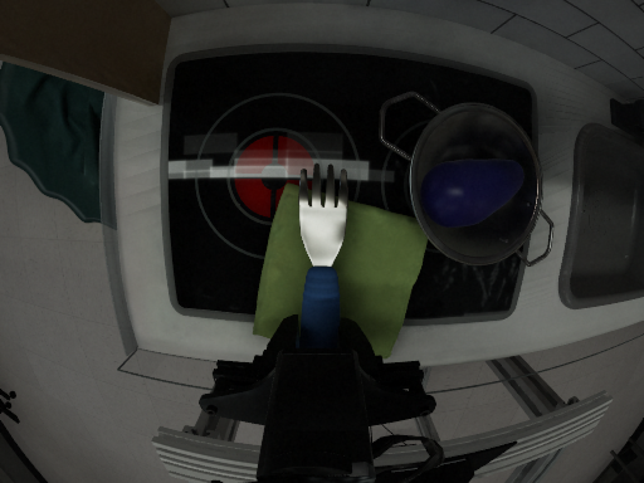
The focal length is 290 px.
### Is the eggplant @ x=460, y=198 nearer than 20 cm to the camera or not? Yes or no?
yes

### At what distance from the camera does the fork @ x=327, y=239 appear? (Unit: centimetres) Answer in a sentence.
The depth of the fork @ x=327, y=239 is 15.0 cm.

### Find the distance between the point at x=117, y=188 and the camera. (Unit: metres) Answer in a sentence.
Relative to the camera, the point at x=117, y=188 sits at a depth of 0.178 m.

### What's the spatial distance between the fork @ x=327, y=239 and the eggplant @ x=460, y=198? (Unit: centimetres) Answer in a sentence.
The vector from the fork @ x=327, y=239 to the eggplant @ x=460, y=198 has a length of 7.3 cm.

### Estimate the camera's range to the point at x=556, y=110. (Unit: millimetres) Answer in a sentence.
In this image, the depth of the point at x=556, y=110 is roughly 164 mm.

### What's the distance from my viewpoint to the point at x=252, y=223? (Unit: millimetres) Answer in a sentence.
From the viewpoint of this photo, the point at x=252, y=223 is 181 mm away.

